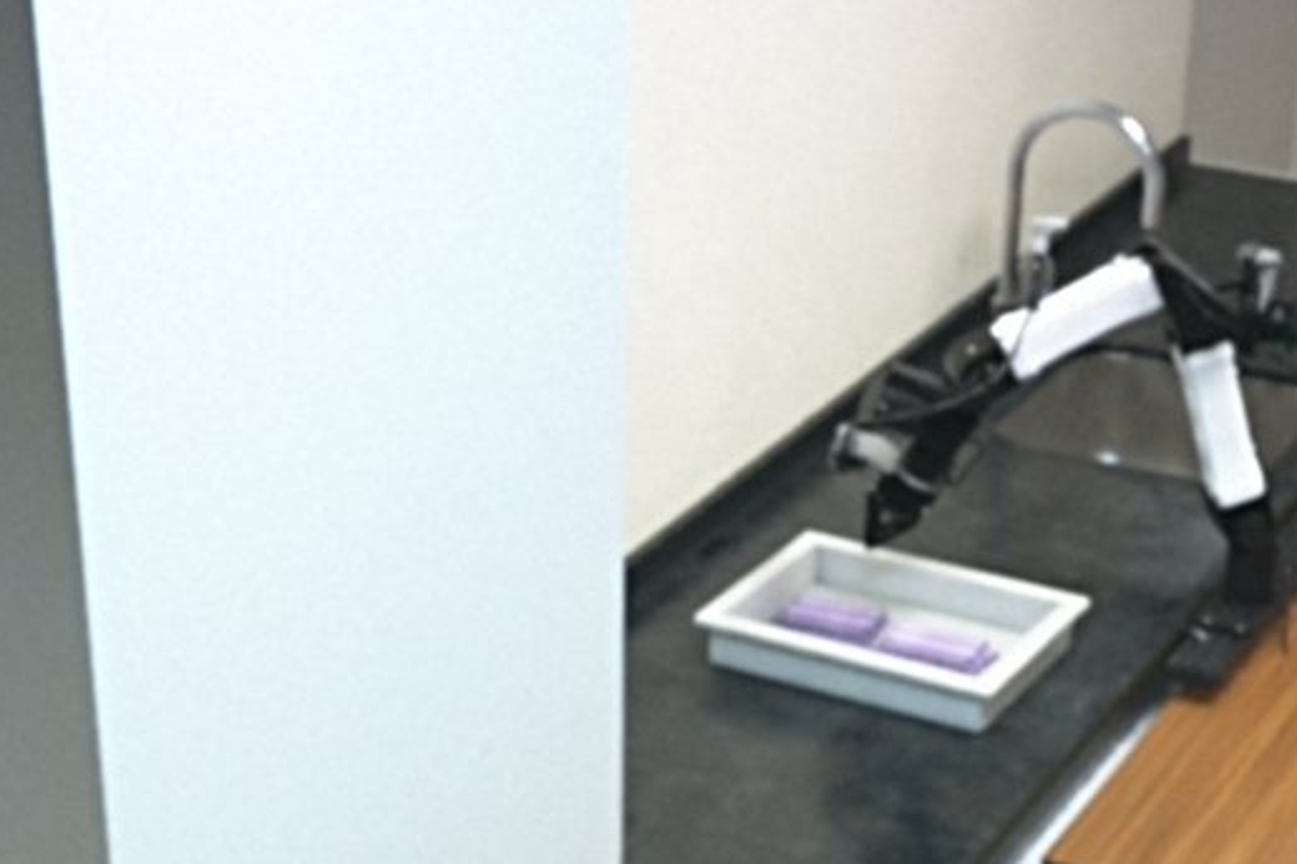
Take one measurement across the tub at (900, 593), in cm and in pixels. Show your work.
Real size ≈ 37.5 cm
Opposite edges: (728, 592), (1045, 668)
Apparent size = √((1045 - 728)² + (668 - 592)²) = 326 px
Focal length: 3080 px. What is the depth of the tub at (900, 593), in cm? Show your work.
Depth = focal length × real size / apparent size = 3080 × 37.5 / 326 = 354.3 cm
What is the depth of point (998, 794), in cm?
326.7
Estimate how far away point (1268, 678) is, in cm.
355.9
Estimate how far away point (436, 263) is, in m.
1.876
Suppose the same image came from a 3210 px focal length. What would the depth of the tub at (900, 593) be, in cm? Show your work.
Depth = focal length × real size / apparent size = 3210 × 37.5 / 326 = 369.2 cm
